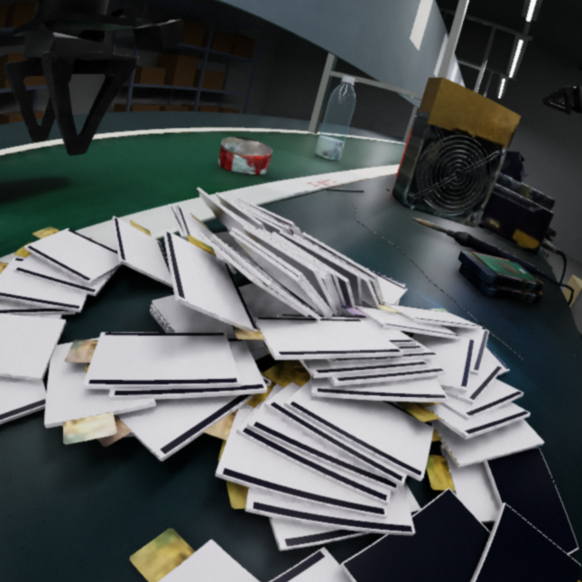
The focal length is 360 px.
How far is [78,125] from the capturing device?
72.1 cm

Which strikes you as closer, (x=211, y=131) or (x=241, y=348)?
(x=241, y=348)

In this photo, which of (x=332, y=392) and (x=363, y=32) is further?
(x=363, y=32)

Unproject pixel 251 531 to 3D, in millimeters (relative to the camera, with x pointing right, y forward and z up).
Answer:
(-15, 108, -87)

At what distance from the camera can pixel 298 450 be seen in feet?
0.41

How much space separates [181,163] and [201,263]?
40.0cm

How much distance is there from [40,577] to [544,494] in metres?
0.22

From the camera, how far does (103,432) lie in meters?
0.10

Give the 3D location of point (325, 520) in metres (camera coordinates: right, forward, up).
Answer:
(0.011, 0.104, -0.078)

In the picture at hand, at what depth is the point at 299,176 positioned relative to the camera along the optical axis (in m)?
0.59

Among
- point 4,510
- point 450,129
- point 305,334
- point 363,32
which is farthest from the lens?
point 363,32

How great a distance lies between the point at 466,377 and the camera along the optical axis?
0.17 m

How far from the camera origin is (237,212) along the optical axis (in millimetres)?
273

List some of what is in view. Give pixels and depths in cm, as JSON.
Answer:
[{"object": "fume fan", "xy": [470, 166], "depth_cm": 53.7}, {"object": "black soldering station", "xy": [512, 207], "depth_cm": 56.8}]

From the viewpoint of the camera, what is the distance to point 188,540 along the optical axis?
100mm

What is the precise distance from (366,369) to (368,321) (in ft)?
0.18

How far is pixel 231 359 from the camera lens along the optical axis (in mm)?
154

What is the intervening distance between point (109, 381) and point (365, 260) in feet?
0.88
